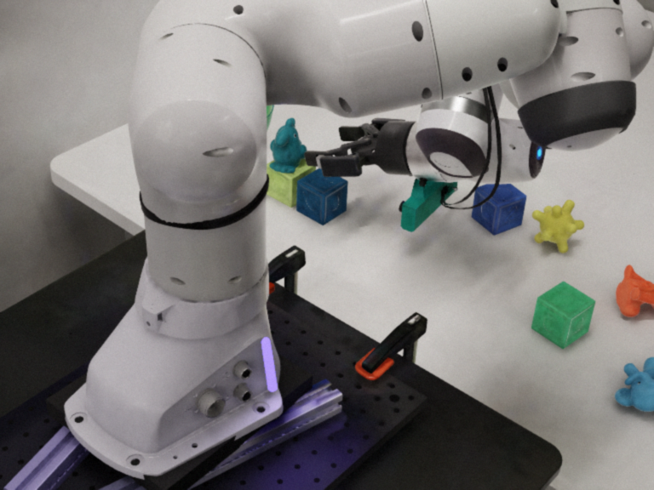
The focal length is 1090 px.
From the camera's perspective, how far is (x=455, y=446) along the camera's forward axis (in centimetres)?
112.0

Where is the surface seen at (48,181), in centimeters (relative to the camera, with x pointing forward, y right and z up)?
(173.2, -44.2, 10.1)

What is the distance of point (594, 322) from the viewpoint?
144.9 centimetres

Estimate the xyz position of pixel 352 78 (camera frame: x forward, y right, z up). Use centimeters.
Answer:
(86.2, 2.0, 13.1)

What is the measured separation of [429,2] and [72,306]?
62.1cm

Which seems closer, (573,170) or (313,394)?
(313,394)

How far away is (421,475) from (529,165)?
1.502 ft

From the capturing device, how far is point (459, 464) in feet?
3.609

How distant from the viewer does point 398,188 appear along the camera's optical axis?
1683 mm

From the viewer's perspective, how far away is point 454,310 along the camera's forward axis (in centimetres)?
145.8

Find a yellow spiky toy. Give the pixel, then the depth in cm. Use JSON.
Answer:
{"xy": [561, 222], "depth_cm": 154.3}

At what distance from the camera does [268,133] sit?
1.797 metres

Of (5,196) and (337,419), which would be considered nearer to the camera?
(337,419)

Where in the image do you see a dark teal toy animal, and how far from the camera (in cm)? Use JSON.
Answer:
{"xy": [293, 147], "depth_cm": 159.2}

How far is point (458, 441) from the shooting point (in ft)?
3.690

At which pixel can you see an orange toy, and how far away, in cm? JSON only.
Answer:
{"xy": [628, 304], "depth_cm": 144.4}

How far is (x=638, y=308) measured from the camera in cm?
144.6

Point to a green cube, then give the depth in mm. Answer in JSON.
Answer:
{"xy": [566, 310], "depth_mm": 1386}

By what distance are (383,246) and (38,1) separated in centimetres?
60.6

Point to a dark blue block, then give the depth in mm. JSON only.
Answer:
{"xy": [315, 202], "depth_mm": 1588}

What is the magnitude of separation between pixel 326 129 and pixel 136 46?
336 millimetres

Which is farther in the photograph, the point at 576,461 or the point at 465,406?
the point at 576,461
